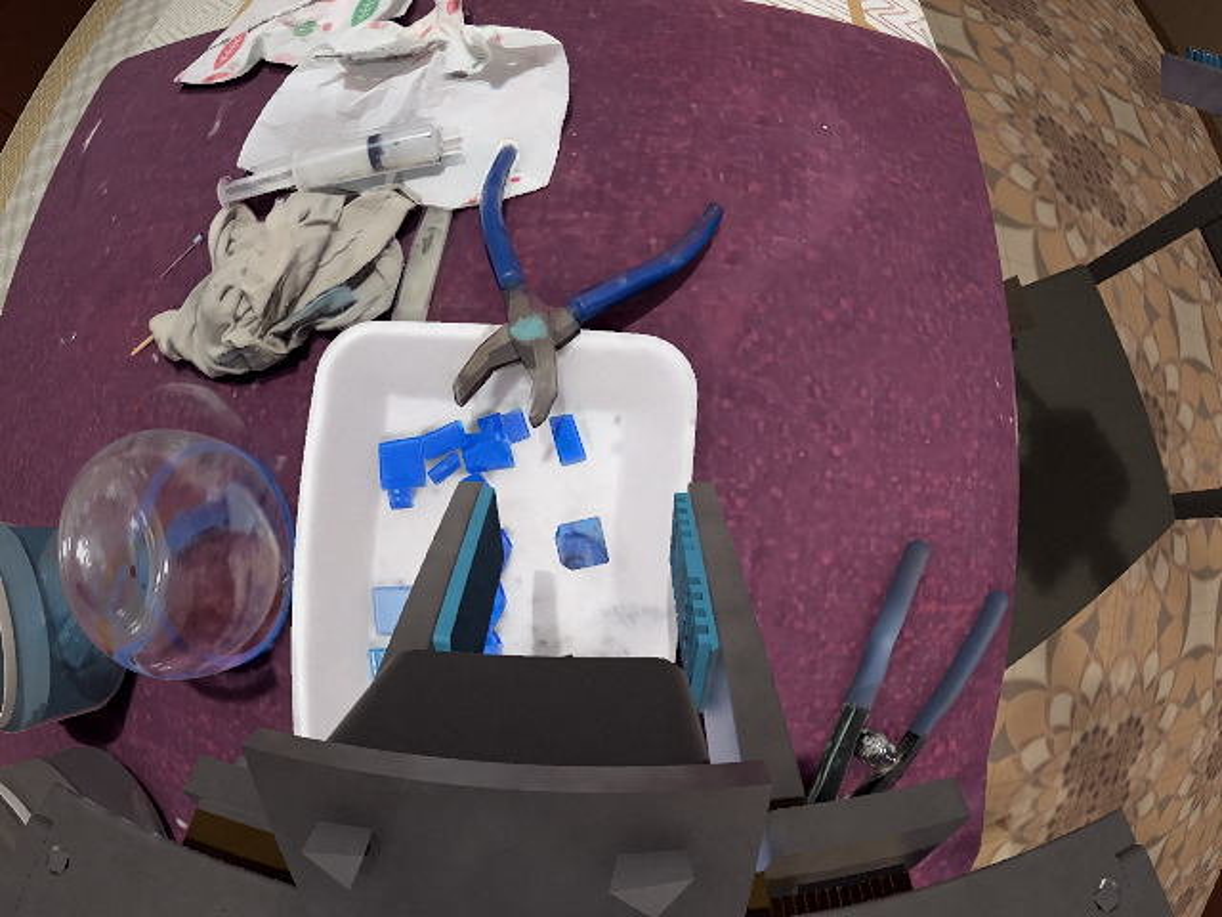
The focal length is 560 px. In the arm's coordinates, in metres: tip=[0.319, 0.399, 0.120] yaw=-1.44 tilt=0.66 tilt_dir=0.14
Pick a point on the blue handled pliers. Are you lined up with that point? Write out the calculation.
Blue handled pliers: pixel (526, 329)
Going straight down, the gripper lands at: (596, 525)
Offset right in the picture ≈ -0.026 m
Offset up in the picture ≈ 0.072 m
Picture right, in the arm's axes = (cos(yaw), sin(yaw)) = (cos(-1.44), sin(-1.44)) = (0.130, -0.991)
Picture up, in the arm's axes = (-sin(yaw), cos(yaw)) = (0.991, 0.130)
Move = offset right * picture right + offset up * picture up = -0.026 * (0.130, -0.991) + 0.072 * (0.991, 0.130) = (0.068, 0.035) m
Target = tip + move = (0.319, 0.399) + (0.068, 0.035) = (0.387, 0.434) m
Distance to move = sqrt(0.068^2 + 0.035^2) = 0.076 m
Lined up (within 0.02 m)? 0.076 >= 0.02, so no
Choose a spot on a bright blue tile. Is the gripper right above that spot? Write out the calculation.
Bright blue tile: pixel (403, 470)
Going straight down, the gripper lands at: (596, 525)
Offset right in the picture ≈ -0.081 m
Offset up in the picture ≈ 0.022 m
Picture right, in the arm's axes = (cos(yaw), sin(yaw)) = (cos(-1.44), sin(-1.44)) = (0.130, -0.991)
Picture up, in the arm's axes = (-sin(yaw), cos(yaw)) = (0.991, 0.130)
Move = offset right * picture right + offset up * picture up = -0.081 * (0.130, -0.991) + 0.022 * (0.991, 0.130) = (0.011, 0.083) m
Target = tip + move = (0.319, 0.399) + (0.011, 0.083) = (0.330, 0.482) m
Distance to move = sqrt(0.011^2 + 0.083^2) = 0.084 m
Lined up (within 0.02 m)? 0.084 >= 0.02, so no
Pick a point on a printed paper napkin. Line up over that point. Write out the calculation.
Printed paper napkin: pixel (251, 42)
Going straight down, the gripper lands at: (596, 525)
Offset right in the picture ≈ -0.240 m
Offset up in the picture ≈ 0.309 m
Picture right, in the arm's axes = (cos(yaw), sin(yaw)) = (cos(-1.44), sin(-1.44)) = (0.130, -0.991)
Picture up, in the arm's axes = (-sin(yaw), cos(yaw)) = (0.991, 0.130)
Move = offset right * picture right + offset up * picture up = -0.240 * (0.130, -0.991) + 0.309 * (0.991, 0.130) = (0.275, 0.278) m
Target = tip + move = (0.319, 0.399) + (0.275, 0.278) = (0.594, 0.677) m
Distance to move = sqrt(0.275^2 + 0.278^2) = 0.391 m
Already lined up (within 0.02 m)? 0.391 >= 0.02, so no
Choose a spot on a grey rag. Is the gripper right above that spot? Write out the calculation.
Grey rag: pixel (268, 287)
Going straight down, the gripper lands at: (596, 525)
Offset right in the picture ≈ -0.144 m
Offset up in the picture ≈ 0.099 m
Picture right, in the arm's axes = (cos(yaw), sin(yaw)) = (cos(-1.44), sin(-1.44)) = (0.130, -0.991)
Picture up, in the arm's axes = (-sin(yaw), cos(yaw)) = (0.991, 0.130)
Move = offset right * picture right + offset up * picture up = -0.144 * (0.130, -0.991) + 0.099 * (0.991, 0.130) = (0.079, 0.156) m
Target = tip + move = (0.319, 0.399) + (0.079, 0.156) = (0.398, 0.555) m
Distance to move = sqrt(0.079^2 + 0.156^2) = 0.175 m
Lined up (within 0.02 m)? 0.175 >= 0.02, so no
